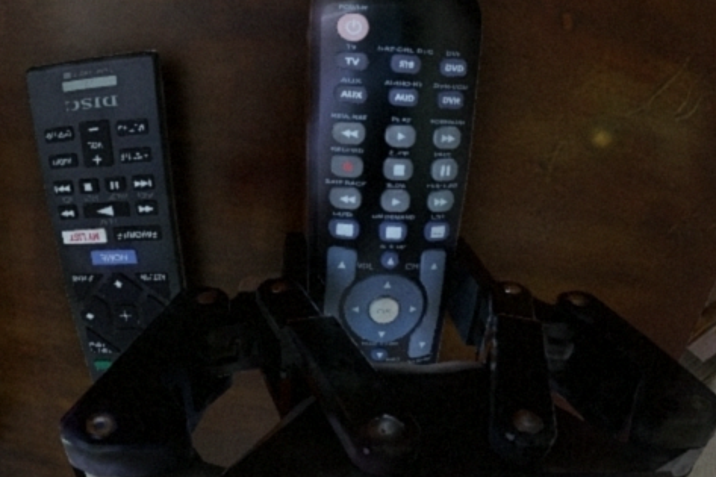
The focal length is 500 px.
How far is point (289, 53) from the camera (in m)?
0.155
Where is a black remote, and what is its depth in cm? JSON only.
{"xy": [427, 32], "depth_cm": 12.1}
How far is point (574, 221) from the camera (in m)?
0.180
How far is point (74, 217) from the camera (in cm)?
15.6
